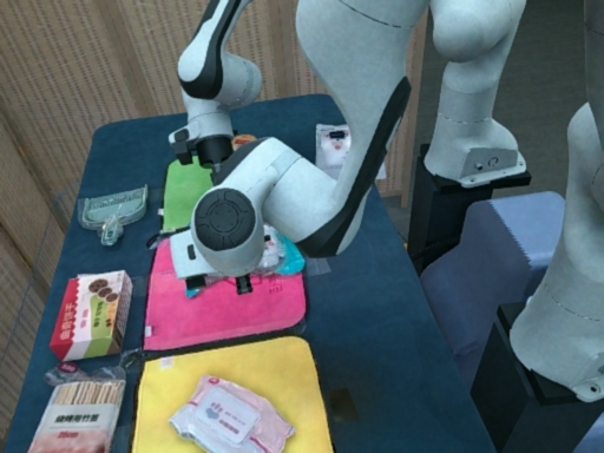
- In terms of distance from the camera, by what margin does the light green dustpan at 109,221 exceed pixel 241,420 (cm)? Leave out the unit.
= 35.7
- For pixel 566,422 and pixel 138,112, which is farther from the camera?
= pixel 138,112
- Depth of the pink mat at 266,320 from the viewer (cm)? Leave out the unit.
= 84.2
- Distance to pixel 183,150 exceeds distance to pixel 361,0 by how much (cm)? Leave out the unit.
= 55.5
